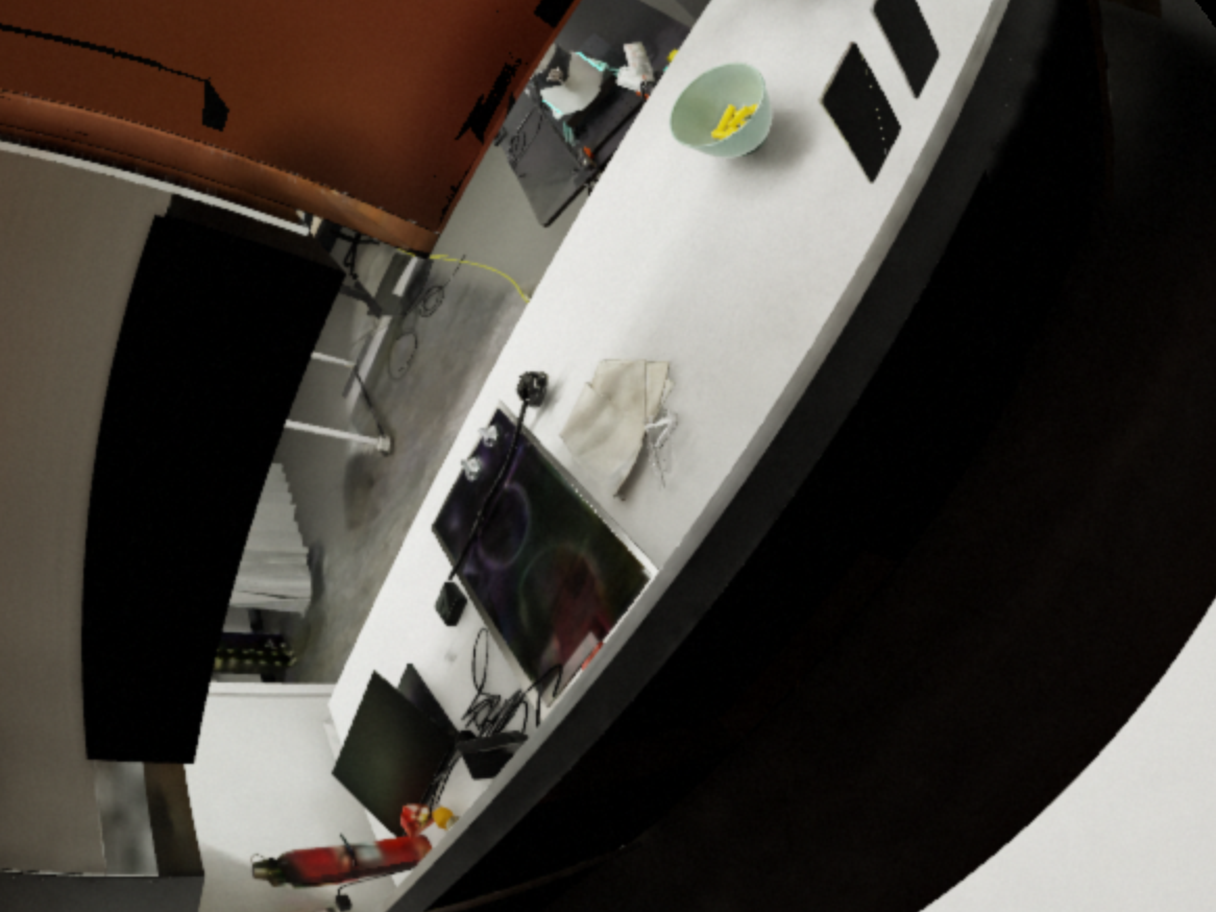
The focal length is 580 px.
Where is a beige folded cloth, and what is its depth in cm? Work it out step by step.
Pixel: (614, 426)
Edges: (589, 473), (639, 359)
Apparent span = sqrt((639 - 589)**2 + (473 - 359)**2) = 124 px
Physical span ~ 18.2 cm
Distance = focal length * physical span / apparent span = 580 * 18.2 / 124 = 85.1 cm
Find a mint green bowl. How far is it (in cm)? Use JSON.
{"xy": [703, 94], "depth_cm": 69.9}
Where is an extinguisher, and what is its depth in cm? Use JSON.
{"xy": [315, 860], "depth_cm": 87.2}
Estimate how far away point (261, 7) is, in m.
0.172
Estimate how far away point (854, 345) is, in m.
0.512
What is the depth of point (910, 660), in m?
1.145
